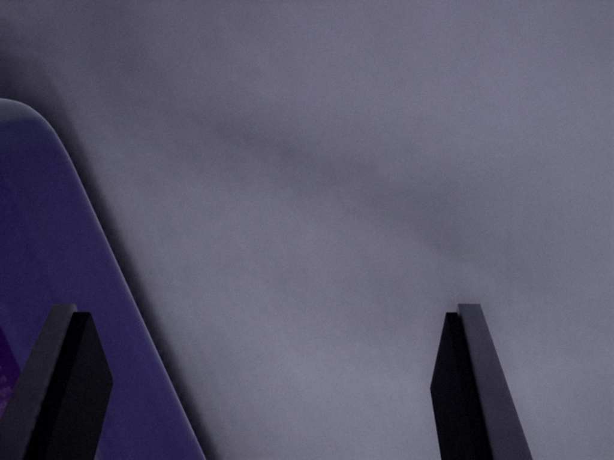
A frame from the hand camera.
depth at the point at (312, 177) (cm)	17.7
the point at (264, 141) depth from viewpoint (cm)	18.3
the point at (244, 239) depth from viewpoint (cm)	19.6
